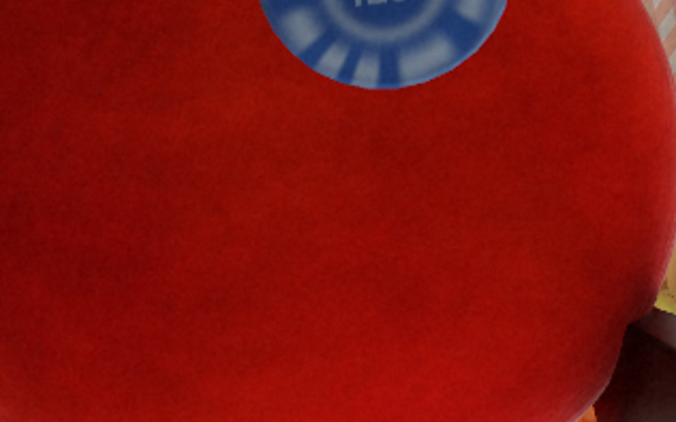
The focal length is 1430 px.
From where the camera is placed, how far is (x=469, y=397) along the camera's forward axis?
12.7 cm

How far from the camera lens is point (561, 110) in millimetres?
122

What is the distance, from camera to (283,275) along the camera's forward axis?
119 millimetres

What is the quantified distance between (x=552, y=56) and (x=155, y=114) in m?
0.034

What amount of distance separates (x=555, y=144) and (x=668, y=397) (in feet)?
0.079

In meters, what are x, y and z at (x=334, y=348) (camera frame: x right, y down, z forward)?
(0.000, 0.012, 0.122)

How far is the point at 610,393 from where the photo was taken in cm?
14.2

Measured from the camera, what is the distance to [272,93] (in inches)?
4.61

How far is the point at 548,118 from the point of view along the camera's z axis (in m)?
0.122

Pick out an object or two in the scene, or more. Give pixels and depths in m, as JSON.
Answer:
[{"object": "large red plush", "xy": [304, 288], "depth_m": 0.120}]

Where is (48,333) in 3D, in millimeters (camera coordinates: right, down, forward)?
(-25, 10, 122)

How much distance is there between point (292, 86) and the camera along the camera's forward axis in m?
0.117

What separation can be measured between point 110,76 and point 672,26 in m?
0.163

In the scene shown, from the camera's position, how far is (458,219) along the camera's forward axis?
0.393ft

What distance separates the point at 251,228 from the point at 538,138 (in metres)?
0.025
